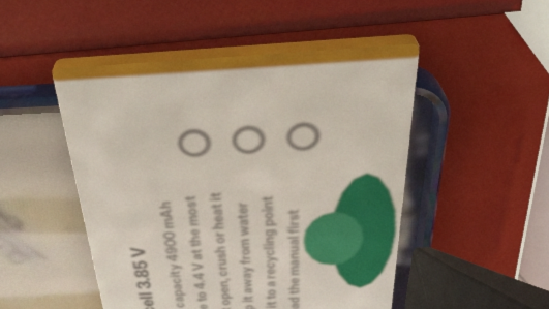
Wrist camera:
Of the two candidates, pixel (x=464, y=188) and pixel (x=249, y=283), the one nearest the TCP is pixel (x=249, y=283).
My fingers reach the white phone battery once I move 0.4 cm right, 1.4 cm up and 1.7 cm forward.
